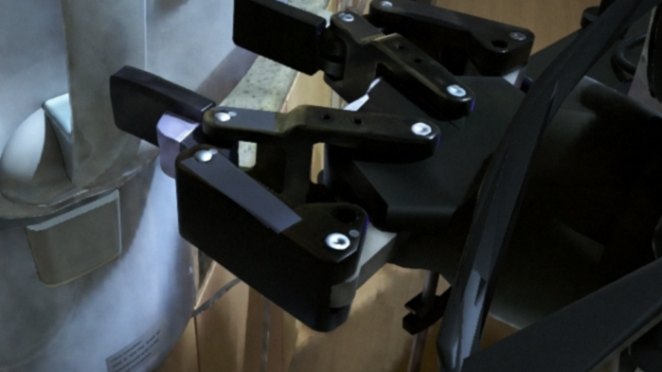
Of the spot at (336, 62) and the spot at (209, 206), which lies nearer to the camera?
Options: the spot at (209, 206) | the spot at (336, 62)
=> the spot at (209, 206)
I want to know how far the spot at (656, 283) is from the spot at (313, 0).
Options: 150.9 centimetres | 102.1 centimetres
=> 102.1 centimetres
Find the depth of the spot at (656, 283).
Options: 10.2 centimetres | 2.7 centimetres | 5.3 centimetres | 1.4 centimetres
=> 10.2 centimetres
